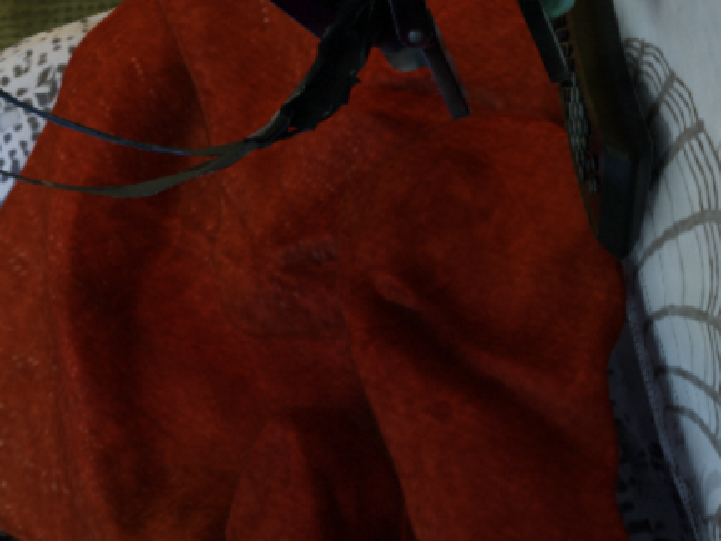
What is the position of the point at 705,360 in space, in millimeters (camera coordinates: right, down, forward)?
(123, 32, 1119)

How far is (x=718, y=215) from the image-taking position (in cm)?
110.4

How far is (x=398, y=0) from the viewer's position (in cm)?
107.9

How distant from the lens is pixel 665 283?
1.143 metres

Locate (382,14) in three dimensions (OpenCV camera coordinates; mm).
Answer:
(8, -89, 1092)

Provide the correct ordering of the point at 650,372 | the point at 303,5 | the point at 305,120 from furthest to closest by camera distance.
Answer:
the point at 650,372 → the point at 303,5 → the point at 305,120

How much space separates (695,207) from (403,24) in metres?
0.127

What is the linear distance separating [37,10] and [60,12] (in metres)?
0.011

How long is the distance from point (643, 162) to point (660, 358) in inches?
3.09

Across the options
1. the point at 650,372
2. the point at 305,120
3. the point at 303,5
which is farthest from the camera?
the point at 650,372

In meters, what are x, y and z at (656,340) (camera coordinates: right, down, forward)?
(0.110, 0.026, 1.162)

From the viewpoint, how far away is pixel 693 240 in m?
1.121

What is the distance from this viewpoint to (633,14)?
46.13 inches

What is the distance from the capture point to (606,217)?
1153 millimetres

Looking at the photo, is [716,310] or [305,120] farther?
[716,310]

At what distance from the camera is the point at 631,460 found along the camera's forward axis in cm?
128.7

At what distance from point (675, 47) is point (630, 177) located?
0.050 meters

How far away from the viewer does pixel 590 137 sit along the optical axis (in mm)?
1164

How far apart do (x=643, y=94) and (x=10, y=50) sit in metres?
0.356

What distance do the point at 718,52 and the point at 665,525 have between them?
0.248 meters

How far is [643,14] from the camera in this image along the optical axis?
3.802 ft
